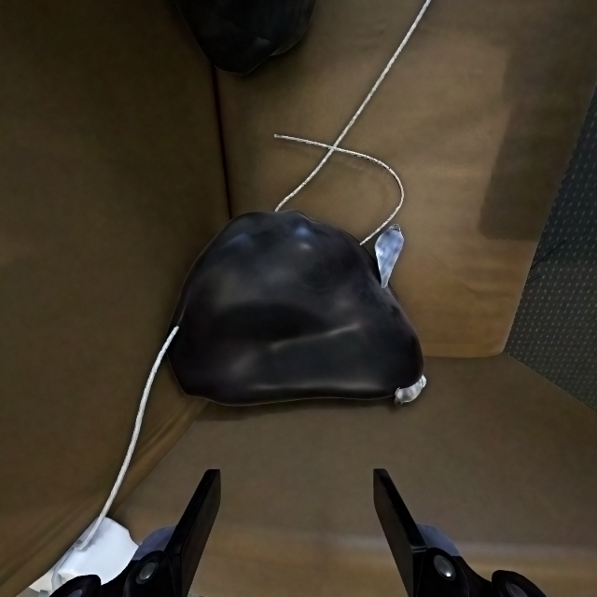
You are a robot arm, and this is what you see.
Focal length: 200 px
(1) Please compare pixel column 351, row 486 and the white cable near column 107, row 506 and say which is nearer to the camera.
Solution: the white cable near column 107, row 506
(2) How long would a straight line from the white cable near column 107, row 506 to pixel column 215, row 308 be in cm?
Solution: ~17.0 cm
(3) What is the direct line distance between pixel column 355, row 445 and pixel column 85, row 299 in cm?
Solution: ~28.4 cm
